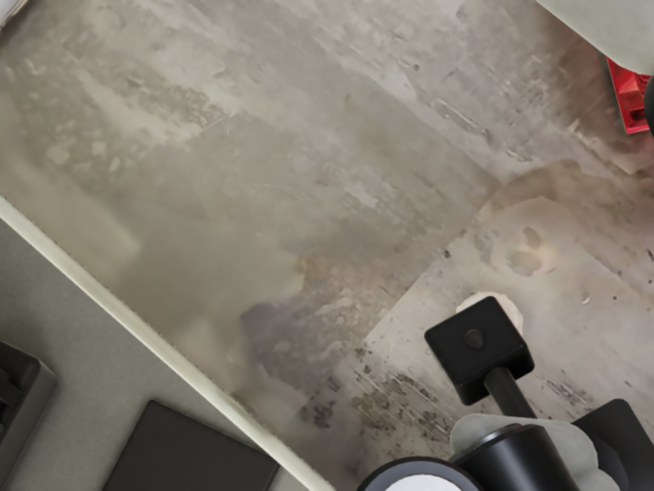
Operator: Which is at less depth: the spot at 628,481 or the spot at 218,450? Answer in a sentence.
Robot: The nearer one is the spot at 628,481.
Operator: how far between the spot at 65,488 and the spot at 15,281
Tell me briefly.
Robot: Just about 223 mm.
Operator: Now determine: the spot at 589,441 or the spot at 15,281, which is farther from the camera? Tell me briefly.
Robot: The spot at 15,281.
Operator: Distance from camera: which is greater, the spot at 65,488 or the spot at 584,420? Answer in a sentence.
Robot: The more distant is the spot at 65,488.
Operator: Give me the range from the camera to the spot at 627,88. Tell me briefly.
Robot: 1107 mm.
